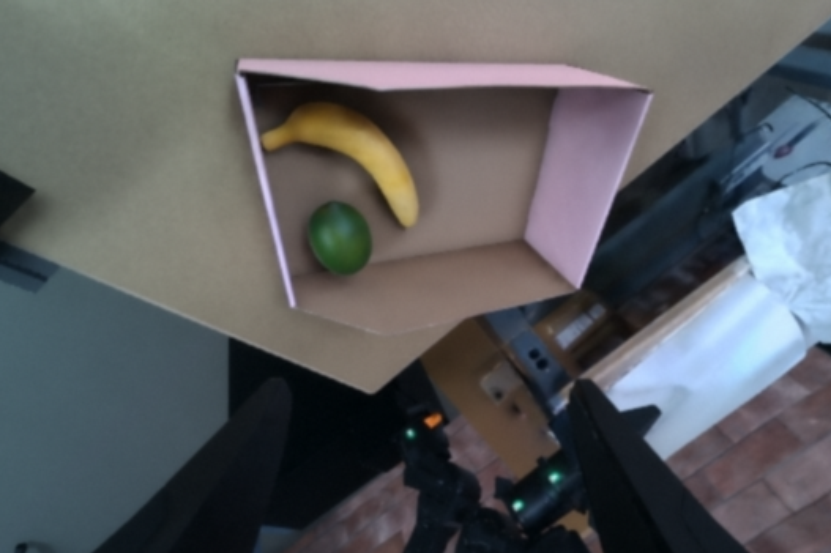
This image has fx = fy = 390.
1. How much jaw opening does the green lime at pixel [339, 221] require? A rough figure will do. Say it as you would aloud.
six centimetres
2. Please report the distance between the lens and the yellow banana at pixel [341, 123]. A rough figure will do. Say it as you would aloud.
thirty-one centimetres
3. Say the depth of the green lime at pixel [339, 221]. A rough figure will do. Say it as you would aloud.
thirty-five centimetres
